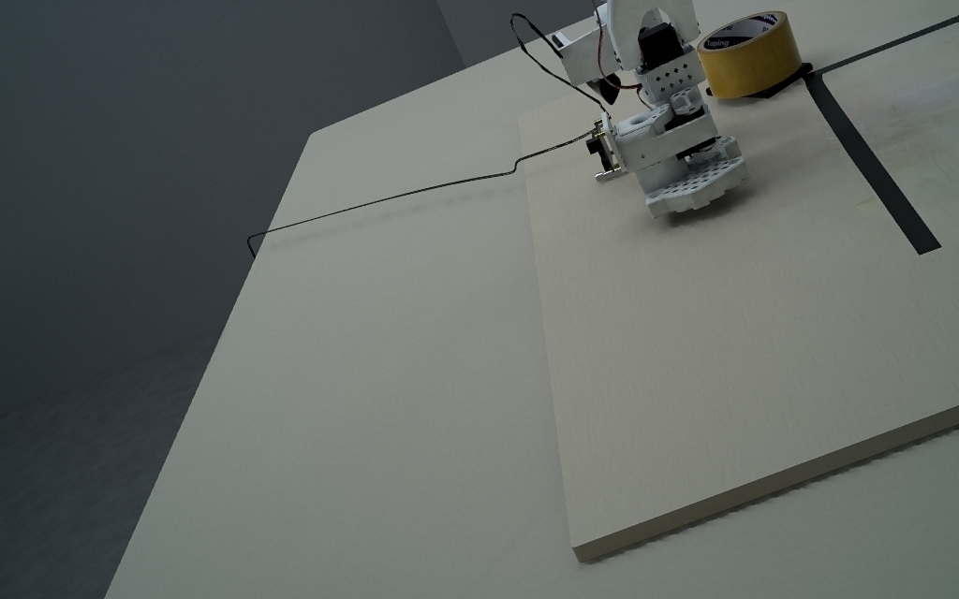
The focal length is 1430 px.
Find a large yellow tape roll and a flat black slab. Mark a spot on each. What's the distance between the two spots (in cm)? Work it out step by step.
Large yellow tape roll: pixel (762, 53), depth ≈ 134.7 cm
Flat black slab: pixel (799, 73), depth ≈ 136.8 cm
Gap across the image ≈ 4.2 cm
Depth gap = 136.8 - 134.7 = 2.1 cm
Straight-line distance = √(gap across the image² + depth gap²) = √(4.2² + 2.1²) = 4.7 cm
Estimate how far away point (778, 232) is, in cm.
109.0
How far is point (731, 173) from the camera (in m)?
1.169
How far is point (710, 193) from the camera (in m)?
1.163
